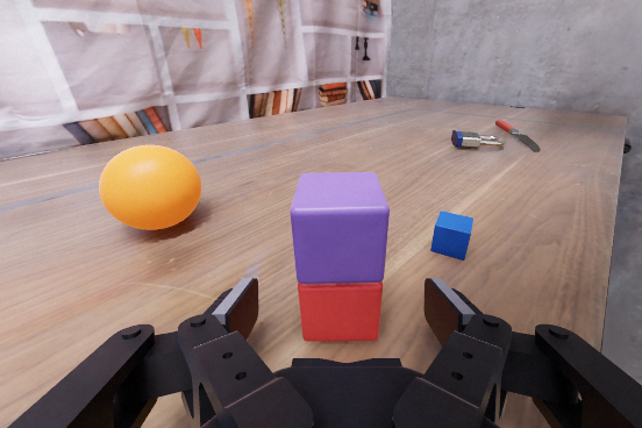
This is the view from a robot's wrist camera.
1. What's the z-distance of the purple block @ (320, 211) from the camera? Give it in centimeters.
10.9
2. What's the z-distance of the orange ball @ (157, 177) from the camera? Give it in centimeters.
21.0
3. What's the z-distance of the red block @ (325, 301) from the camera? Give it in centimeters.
13.1
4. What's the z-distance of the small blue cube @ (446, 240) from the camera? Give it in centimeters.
20.2
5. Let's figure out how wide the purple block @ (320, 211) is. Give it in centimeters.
4.0
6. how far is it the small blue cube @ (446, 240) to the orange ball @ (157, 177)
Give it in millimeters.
229
